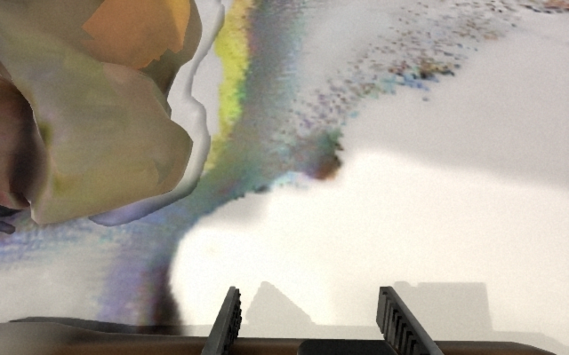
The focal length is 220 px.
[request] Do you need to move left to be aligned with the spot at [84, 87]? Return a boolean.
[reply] true
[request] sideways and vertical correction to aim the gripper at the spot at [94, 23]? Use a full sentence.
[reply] Lining up the fingers on the spot at [94, 23] means moving them 14.6 cm left and 17.0 cm up.
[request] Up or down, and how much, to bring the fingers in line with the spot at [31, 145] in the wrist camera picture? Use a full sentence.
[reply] The gripper's vertical error to the spot at [31, 145], expressed in its own frame, is 8.9 cm up.
